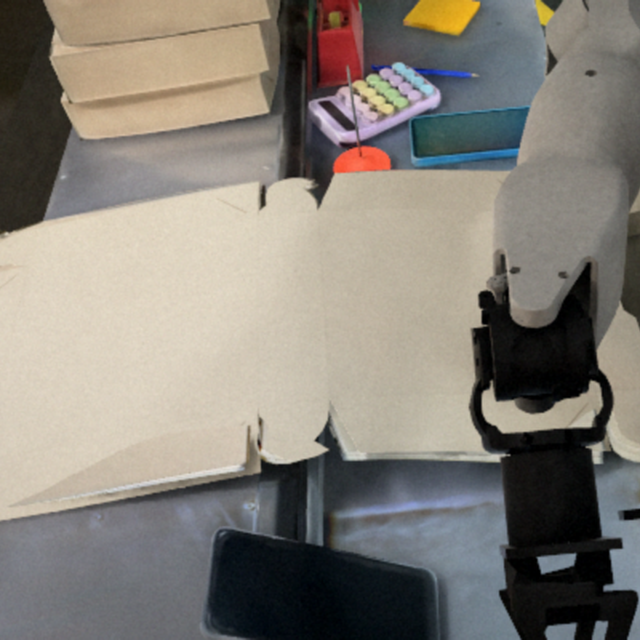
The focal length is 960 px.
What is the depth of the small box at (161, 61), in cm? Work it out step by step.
True size ≈ 22.8 cm
Endpoints: (53, 66), (268, 57)
Apparent size = √((268 − 53)² + (66 − 57)²) = 215 px
Distance = focal length × true size ÷ apparent size = 960 × 22.8 ÷ 215 = 101.8 cm
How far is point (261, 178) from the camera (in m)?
1.056
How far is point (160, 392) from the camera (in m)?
0.831
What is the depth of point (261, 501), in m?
0.776
